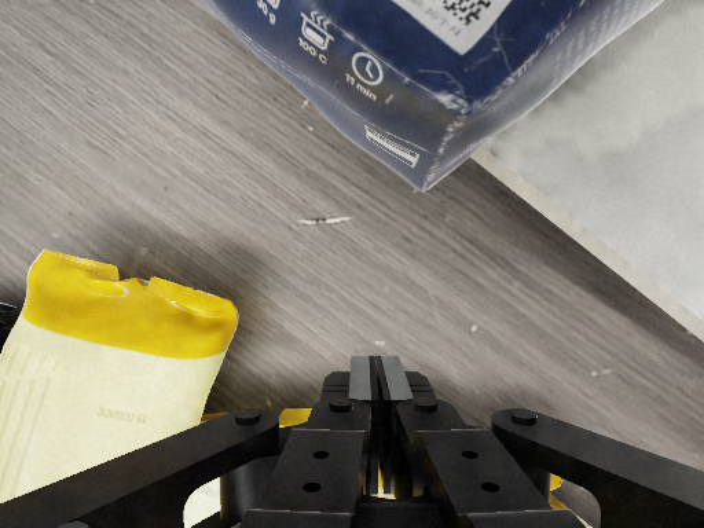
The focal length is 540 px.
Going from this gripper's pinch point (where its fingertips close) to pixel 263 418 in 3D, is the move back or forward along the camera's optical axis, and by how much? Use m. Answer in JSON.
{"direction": "back", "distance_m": 0.043}

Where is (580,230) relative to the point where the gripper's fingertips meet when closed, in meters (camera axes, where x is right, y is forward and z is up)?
(0.071, 0.032, 0.048)

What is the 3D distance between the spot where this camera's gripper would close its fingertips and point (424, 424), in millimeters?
47

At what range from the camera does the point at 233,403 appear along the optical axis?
9.51 inches

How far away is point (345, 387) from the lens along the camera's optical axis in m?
0.136

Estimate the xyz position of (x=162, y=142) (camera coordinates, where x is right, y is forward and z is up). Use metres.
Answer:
(-0.089, 0.253, 0.057)

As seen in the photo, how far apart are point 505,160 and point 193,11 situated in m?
0.173

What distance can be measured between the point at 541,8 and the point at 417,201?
5.23 inches

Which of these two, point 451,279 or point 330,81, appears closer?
point 330,81

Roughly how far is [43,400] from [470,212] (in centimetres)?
19.0

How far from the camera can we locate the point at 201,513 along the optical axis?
0.205 metres

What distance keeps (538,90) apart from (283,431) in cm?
9.7

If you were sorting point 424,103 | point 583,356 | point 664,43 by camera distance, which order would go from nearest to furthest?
point 424,103
point 664,43
point 583,356

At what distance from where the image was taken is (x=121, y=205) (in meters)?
0.251

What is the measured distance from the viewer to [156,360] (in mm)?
200

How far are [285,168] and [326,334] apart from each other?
0.079 metres

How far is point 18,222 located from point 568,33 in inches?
9.75

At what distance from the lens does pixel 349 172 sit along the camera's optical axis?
0.813 feet

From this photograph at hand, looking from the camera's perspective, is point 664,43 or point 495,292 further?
point 495,292

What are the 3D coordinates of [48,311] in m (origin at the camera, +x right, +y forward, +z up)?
(-0.118, 0.209, -0.018)

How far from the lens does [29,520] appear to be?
0.072 metres

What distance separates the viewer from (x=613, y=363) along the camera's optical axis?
23.6 cm

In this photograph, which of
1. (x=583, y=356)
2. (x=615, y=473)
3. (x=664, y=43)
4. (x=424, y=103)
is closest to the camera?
(x=615, y=473)

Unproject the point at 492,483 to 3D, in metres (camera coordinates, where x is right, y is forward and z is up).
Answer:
(0.019, 0.072, -0.029)

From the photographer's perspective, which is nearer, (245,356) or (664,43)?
(664,43)

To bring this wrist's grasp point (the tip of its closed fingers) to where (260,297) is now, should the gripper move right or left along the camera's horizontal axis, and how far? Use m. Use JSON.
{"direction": "left", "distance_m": 0.048}

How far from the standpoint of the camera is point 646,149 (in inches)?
6.98
